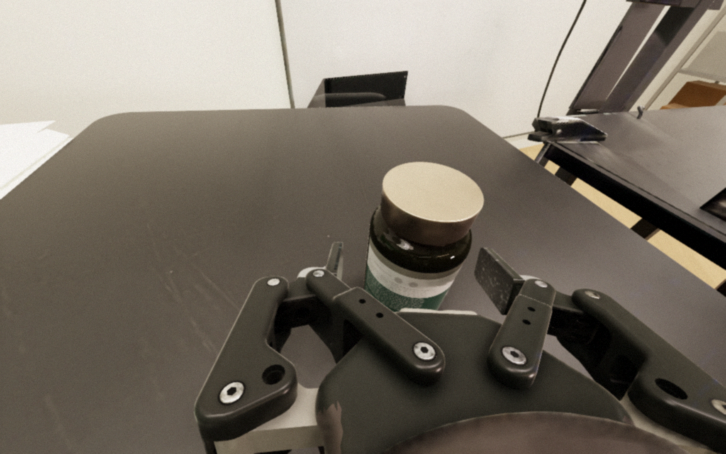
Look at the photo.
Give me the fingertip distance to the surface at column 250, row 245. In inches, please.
6.4 in.
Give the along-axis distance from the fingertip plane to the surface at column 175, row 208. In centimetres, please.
11.4 cm.
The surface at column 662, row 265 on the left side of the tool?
No.
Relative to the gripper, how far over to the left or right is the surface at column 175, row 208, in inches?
Left: 9.6 in.
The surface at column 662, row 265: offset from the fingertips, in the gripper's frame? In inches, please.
Right: 11.0 in, down: 2.2 in and forward: 3.0 in.
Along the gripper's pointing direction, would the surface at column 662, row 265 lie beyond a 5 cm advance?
Yes.
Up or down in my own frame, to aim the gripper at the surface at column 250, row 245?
Down.
